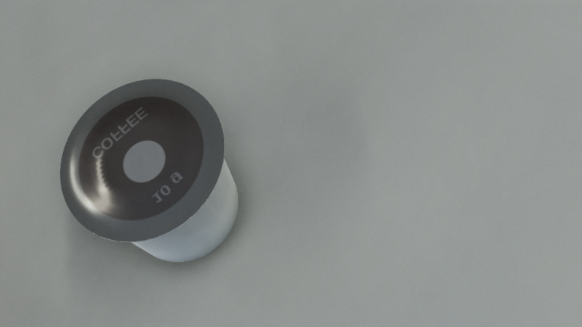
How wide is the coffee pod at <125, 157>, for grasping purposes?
To grasp the coffee pod at <125, 157>, the gripper must open about 2.2 in.
